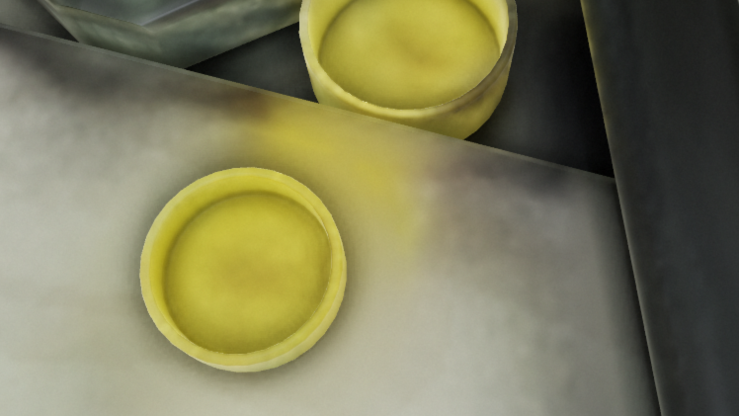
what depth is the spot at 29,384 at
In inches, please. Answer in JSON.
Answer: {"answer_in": 4.7}
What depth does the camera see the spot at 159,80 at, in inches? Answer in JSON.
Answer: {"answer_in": 5.2}
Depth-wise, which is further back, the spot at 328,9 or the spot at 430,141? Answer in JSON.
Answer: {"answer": "spot at 328,9"}
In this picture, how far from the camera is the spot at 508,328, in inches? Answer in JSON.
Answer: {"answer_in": 4.6}
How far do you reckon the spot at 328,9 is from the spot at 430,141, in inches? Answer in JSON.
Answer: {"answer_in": 1.4}
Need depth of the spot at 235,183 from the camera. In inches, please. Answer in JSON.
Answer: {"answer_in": 4.7}
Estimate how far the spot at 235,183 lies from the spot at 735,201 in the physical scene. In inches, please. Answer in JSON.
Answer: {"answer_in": 2.6}
